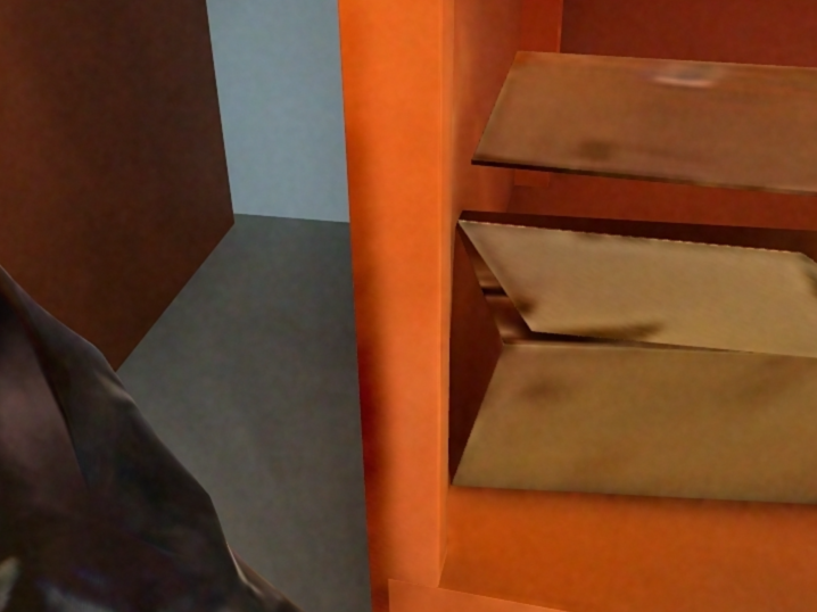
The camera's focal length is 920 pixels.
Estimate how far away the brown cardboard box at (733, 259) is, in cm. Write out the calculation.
Real size ≈ 28.6 cm
Opposite edges: (721, 499), (743, 63)
Apparent size = sqrt((743 - 721)^2 + (499 - 63)^2) = 437 px
Depth = focal length * real size / apparent size = 920 * 28.6 / 437 = 60.2 cm
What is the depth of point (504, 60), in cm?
86.9
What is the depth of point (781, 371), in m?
0.54
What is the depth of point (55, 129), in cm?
89.1
